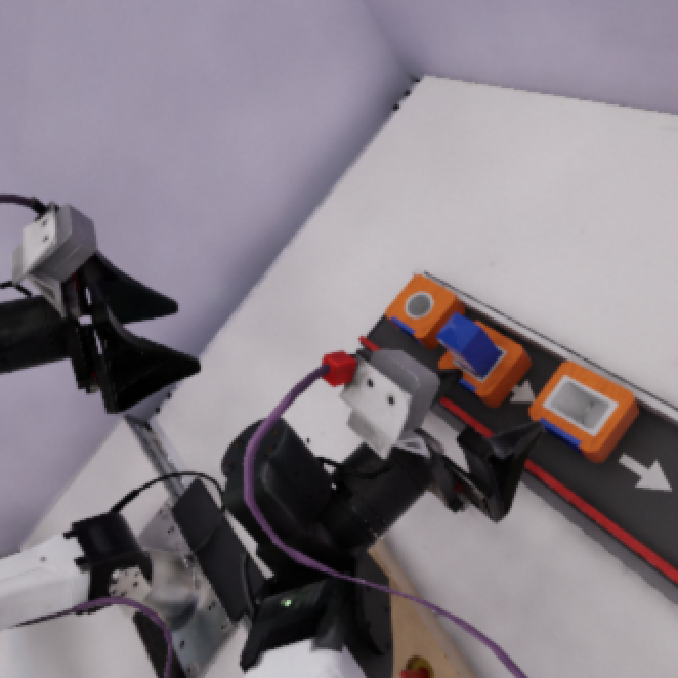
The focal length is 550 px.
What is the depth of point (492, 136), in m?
0.741
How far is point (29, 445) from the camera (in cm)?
82.3
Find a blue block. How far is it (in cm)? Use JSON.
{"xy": [472, 353], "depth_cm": 49.7}
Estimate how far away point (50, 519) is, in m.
0.886
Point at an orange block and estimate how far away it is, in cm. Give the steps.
Location: (580, 400)
Endpoints: (563, 442), (605, 379)
Span in pixels = sqrt((605 - 563)^2 + (442 - 379)^2) = 76 px
Actual span: about 6.5 cm
Depth = focal length * actual span / span in pixels = 550 * 6.5 / 76 = 47.0 cm
